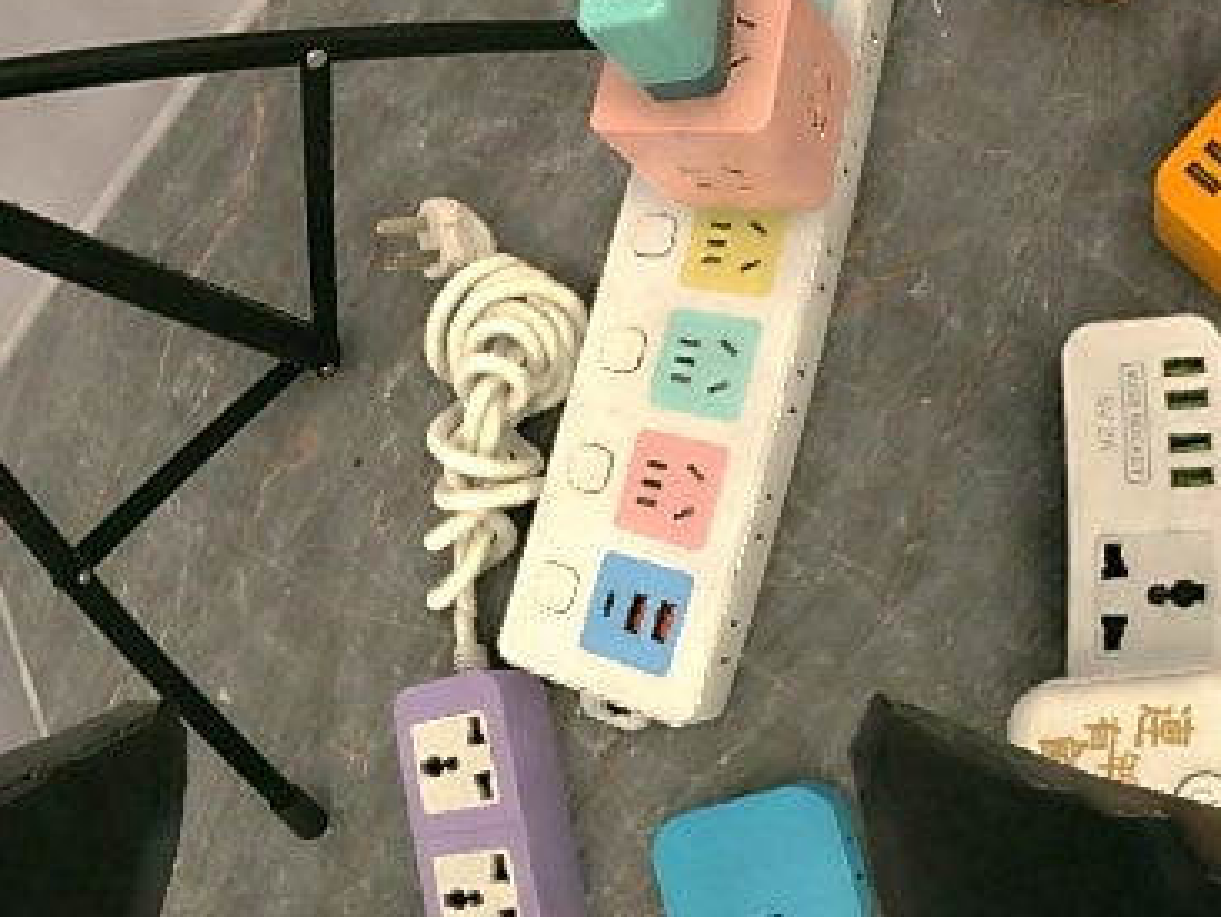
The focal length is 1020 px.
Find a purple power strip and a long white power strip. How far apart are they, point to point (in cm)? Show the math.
Purple power strip: at (532, 878), depth ≈ 31.4 cm
Long white power strip: at (672, 528), depth ≈ 32.1 cm
Offset in the image plane ≈ 12.8 cm
Depth offset = 32.1 − 31.4 = 0.7 cm
Straight-line distance = √(offset in the image plane² + depth offset²) = √(12.8² + 0.7²) = 12.8 cm
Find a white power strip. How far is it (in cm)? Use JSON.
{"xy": [1122, 591], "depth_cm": 24.1}
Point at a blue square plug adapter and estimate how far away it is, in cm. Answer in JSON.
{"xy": [708, 865], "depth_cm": 29.8}
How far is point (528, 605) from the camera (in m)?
0.34
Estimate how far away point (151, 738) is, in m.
0.10
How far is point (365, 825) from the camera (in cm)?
39.3
